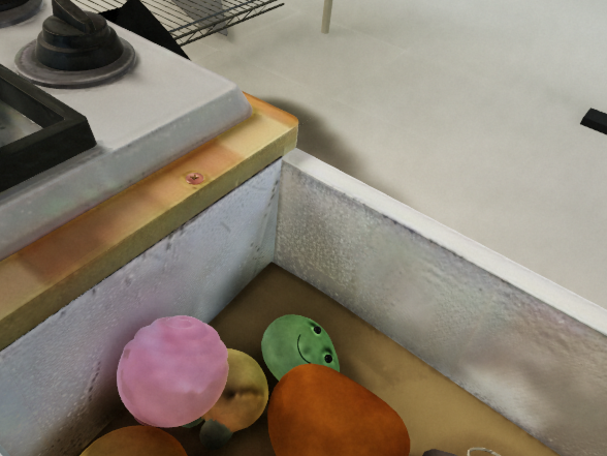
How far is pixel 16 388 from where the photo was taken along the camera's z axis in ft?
0.557

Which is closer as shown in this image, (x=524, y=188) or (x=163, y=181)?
(x=163, y=181)

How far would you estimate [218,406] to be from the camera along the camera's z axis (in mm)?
213

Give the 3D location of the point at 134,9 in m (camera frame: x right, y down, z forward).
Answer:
(-0.373, -0.481, 1.159)

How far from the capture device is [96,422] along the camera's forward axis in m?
0.219

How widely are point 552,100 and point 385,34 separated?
54.8 cm

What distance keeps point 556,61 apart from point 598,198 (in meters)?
0.679

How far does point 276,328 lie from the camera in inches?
8.92

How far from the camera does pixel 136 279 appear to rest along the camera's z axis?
0.194 m

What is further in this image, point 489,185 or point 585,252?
point 489,185

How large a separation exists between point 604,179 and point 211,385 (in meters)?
1.268

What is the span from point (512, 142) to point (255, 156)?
1216mm

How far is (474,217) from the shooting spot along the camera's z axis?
3.559ft

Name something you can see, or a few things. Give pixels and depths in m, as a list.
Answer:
- pink ball [154, 371]: 0.186 m
- stove knob [73, 44]: 0.218 m

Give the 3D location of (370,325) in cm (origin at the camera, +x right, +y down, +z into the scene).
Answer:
(3.3, 4.7, 26.1)

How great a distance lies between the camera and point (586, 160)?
1.271 m

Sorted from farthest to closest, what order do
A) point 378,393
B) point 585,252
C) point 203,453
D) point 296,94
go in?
1. point 296,94
2. point 585,252
3. point 378,393
4. point 203,453

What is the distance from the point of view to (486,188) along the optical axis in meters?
1.158
